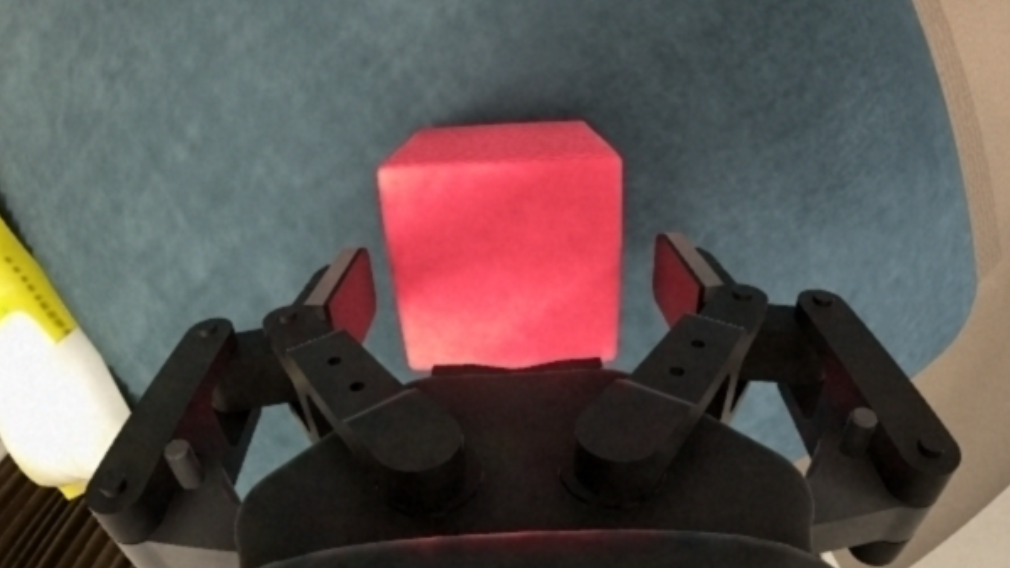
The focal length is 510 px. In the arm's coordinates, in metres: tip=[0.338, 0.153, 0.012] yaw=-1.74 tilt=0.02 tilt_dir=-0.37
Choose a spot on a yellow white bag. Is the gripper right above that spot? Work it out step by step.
Yellow white bag: at (56, 363)
Where the gripper would land: (510, 199)
Error right in the image ≈ -0.284 m
Error up in the image ≈ -0.079 m
Image right, in the arm's axes = (cos(yaw), sin(yaw)) = (cos(-1.74), sin(-1.74)) = (-0.168, -0.986)
Image up, in the arm's axes = (-sin(yaw), cos(yaw)) = (0.986, -0.168)
Move = error right * image right + error up * image up = -0.284 * (-0.168, -0.986) + (-0.079) * (0.986, -0.168) = (-0.030, 0.293) m
Goal = tip + move = (0.338, 0.153) + (-0.030, 0.293) = (0.308, 0.446) m
Distance to move = sqrt((-0.030)^2 + 0.293^2) = 0.295 m
Lined up (within 0.02 m)? 0.295 >= 0.02, so no
